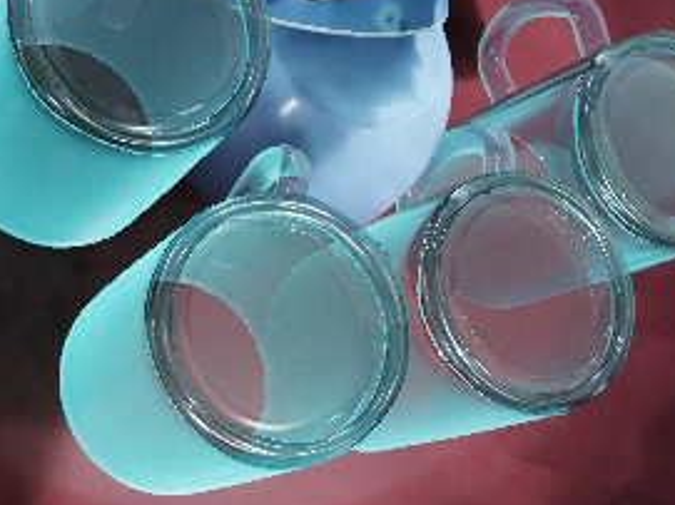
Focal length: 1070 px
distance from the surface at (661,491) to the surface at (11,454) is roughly 17.9 centimeters
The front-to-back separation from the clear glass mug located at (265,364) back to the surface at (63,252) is 7.3 centimeters.
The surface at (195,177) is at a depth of 31.9 centimeters.
